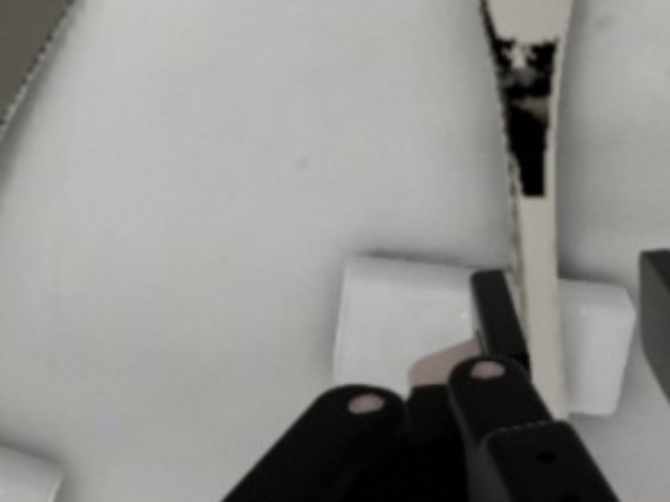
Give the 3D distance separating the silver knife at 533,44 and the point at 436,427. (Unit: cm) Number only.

10.3

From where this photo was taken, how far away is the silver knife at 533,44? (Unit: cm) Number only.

23.1

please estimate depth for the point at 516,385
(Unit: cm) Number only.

15.7

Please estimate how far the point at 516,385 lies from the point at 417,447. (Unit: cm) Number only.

1.7

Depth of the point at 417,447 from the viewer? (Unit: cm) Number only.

15.7

